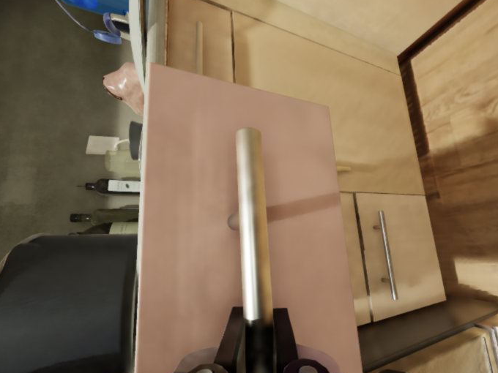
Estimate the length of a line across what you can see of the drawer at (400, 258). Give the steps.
Physical size ~ 29.4 cm
Endpoints: (391, 194), (408, 311)
Size in pixels = sqrt((408 - 391)**2 + (311 - 194)**2) = 118 px
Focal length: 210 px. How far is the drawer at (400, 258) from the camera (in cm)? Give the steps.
Depth = focal length * physical size / size in pixels = 210 * 29.4 / 118 = 52.3 cm
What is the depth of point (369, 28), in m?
0.619
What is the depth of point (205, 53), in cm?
42.6
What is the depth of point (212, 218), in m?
0.113
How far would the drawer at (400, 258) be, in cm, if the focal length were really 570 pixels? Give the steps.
Depth = focal length * physical size / size in pixels = 570 * 29.4 / 118 = 142.0 cm
